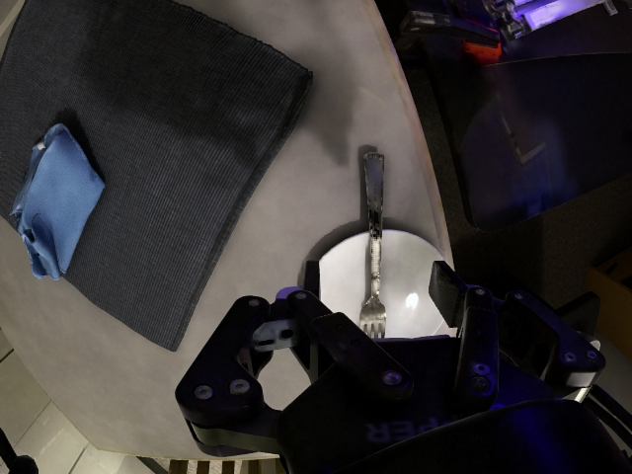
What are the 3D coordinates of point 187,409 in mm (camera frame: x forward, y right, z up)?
(63, -33, -44)

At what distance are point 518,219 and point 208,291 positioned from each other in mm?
327

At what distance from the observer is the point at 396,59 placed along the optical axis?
0.207 metres

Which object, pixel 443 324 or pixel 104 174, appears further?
pixel 443 324

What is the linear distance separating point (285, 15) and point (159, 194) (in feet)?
0.619

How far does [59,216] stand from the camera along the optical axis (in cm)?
21.4

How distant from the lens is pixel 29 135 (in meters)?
0.219

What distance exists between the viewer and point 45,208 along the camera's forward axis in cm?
19.7

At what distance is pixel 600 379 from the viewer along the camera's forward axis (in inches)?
31.46

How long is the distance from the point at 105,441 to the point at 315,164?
0.662 metres

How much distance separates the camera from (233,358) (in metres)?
0.081

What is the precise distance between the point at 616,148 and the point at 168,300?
568 millimetres

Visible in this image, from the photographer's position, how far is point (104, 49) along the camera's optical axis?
19.6 centimetres

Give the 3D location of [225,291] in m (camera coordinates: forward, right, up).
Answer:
(0.274, -0.086, -0.052)

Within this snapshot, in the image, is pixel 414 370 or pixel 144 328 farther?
pixel 144 328

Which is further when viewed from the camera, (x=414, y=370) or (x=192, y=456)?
(x=192, y=456)

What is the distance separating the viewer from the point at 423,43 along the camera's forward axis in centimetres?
21.9

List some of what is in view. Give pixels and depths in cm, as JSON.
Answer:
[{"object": "blue cloth napkin", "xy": [56, 169], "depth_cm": 18.9}, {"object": "fork", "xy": [374, 159], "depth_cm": 22.4}]
